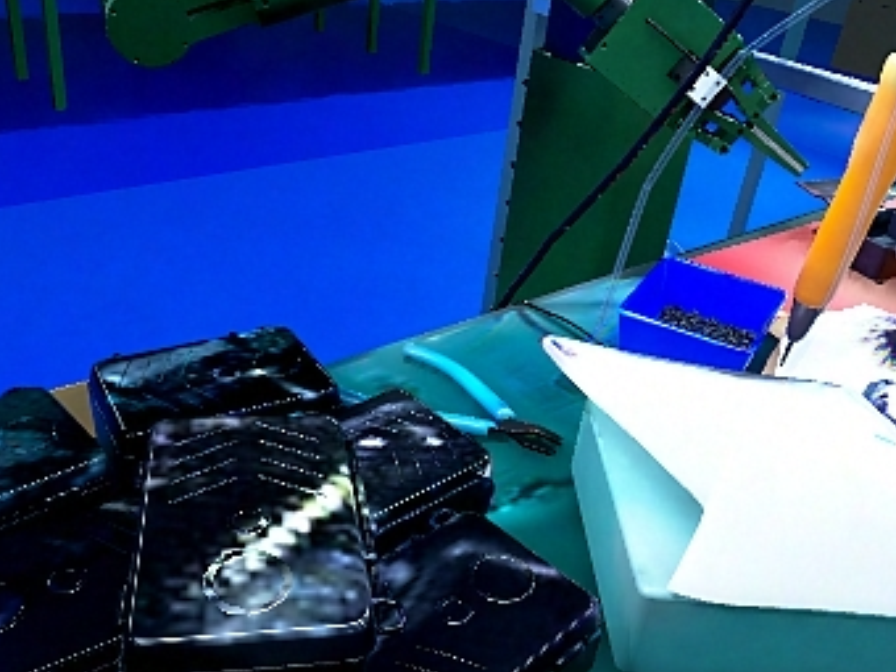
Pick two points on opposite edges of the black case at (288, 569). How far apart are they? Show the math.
Physical size: about 8.2 cm
Endpoints: (129, 573), (379, 567)
Size in pixels = sqrt((379 - 129)^2 + (573 - 567)^2) = 250 px
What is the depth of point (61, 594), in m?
0.341
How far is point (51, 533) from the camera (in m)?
0.368
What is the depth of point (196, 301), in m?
2.165
